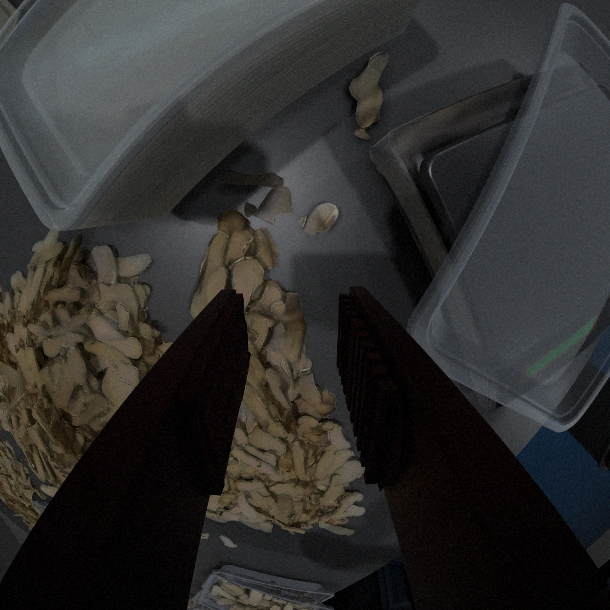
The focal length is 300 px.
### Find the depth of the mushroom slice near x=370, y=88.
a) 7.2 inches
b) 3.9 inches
a) 7.2 inches

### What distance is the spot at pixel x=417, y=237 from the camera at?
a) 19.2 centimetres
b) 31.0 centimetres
a) 19.2 centimetres

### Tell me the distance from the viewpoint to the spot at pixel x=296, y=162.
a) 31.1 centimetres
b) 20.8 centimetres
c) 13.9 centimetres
b) 20.8 centimetres

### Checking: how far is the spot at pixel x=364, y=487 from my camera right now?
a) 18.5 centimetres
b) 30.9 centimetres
b) 30.9 centimetres

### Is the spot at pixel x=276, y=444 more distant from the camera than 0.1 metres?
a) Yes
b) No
a) Yes

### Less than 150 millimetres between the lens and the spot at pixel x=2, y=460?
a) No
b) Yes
a) No

